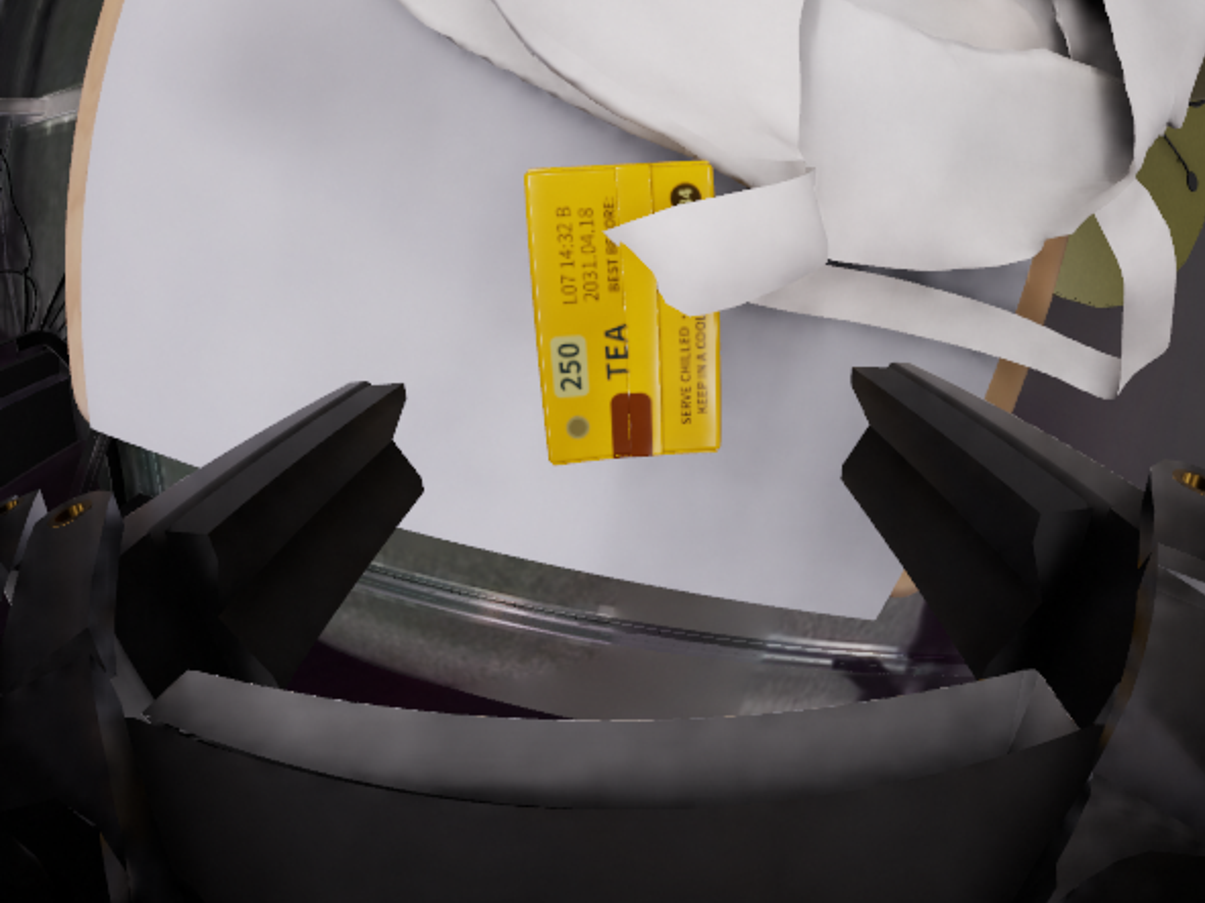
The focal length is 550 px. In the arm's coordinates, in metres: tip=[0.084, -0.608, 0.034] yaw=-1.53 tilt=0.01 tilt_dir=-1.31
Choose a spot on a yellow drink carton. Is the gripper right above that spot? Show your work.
Yellow drink carton: at (659, 374)
Spot straight below the gripper: (629, 391)
Gap right in the picture ≈ 0.006 m
Gap up in the picture ≈ 0.004 m
Picture right, in the arm's axes = (cos(yaw), sin(yaw)) = (cos(-1.53), sin(-1.53)) = (0.041, -0.999)
Picture up, in the arm's axes = (-sin(yaw), cos(yaw)) = (0.999, 0.041)
Move = gap right · picture right + gap up · picture up = 0.006 · (0.041, -0.999) + 0.004 · (0.999, 0.041) = (0.004, -0.006) m
Goal = tip + move = (0.084, -0.608) + (0.004, -0.006) = (0.088, -0.614) m
Length of the move = √(0.004² + (-0.006)²) = 0.007 m
Lined up (within 0.02 m)? 0.007 < 0.02, so yes
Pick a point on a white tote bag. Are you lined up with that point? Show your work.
White tote bag: at (673, 5)
Spot straight below the gripper: (629, 391)
Gap right in the picture ≈ 0.014 m
Gap up in the picture ≈ 0.103 m
Picture right, in the arm's axes = (cos(yaw), sin(yaw)) = (cos(-1.53), sin(-1.53)) = (0.041, -0.999)
Picture up, in the arm's axes = (-sin(yaw), cos(yaw)) = (0.999, 0.041)
Move = gap right · picture right + gap up · picture up = 0.014 · (0.041, -0.999) + 0.103 · (0.999, 0.041) = (0.103, -0.010) m
Goal = tip + move = (0.084, -0.608) + (0.103, -0.010) = (0.187, -0.618) m
Length of the move = √(0.103² + (-0.010)²) = 0.103 m
Lined up (within 0.02 m)? 0.103 ≥ 0.02, so no
